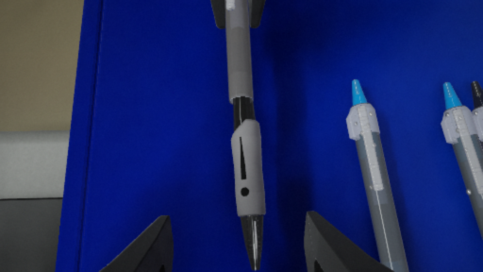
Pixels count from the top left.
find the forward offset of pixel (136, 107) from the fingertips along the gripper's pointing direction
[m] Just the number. 0.069
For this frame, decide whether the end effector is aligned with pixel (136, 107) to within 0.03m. No
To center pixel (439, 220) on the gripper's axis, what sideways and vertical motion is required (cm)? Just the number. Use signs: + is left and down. [-8.7, 2.6]
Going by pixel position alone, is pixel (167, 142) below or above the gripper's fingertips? Above
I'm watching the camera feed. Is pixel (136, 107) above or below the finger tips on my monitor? Above
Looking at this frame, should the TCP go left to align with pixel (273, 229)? No
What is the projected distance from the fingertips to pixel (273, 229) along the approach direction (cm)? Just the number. 2.9
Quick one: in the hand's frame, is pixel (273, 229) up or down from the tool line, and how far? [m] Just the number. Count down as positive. 0.027
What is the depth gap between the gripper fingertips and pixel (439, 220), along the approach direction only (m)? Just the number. 0.030
